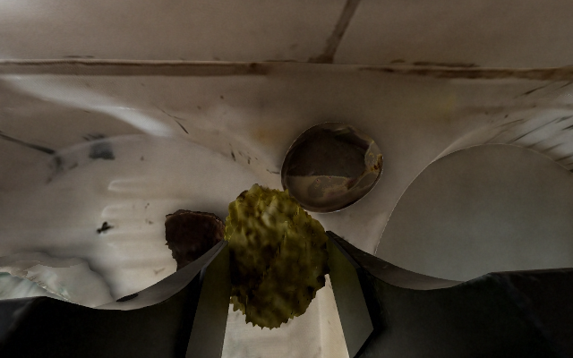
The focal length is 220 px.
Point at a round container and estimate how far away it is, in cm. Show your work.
Position in the image: (329, 171)
Edges: (299, 136), (361, 198)
Apparent size = √((361 − 299)² + (198 − 136)²) = 88 px
Real size ≈ 8.3 cm
Distance = focal length × real size ÷ apparent size = 220 × 8.3 ÷ 88 = 20.8 cm
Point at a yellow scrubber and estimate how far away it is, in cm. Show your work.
Position in the image: (276, 225)
Edges: (271, 188), (284, 322)
Apparent size = √((284 − 271)² + (322 − 188)²) = 135 px
Real size ≈ 7.4 cm
Distance = focal length × real size ÷ apparent size = 220 × 7.4 ÷ 135 = 12.1 cm
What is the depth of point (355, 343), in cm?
9.2
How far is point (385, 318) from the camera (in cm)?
6.9
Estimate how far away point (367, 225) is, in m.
0.23
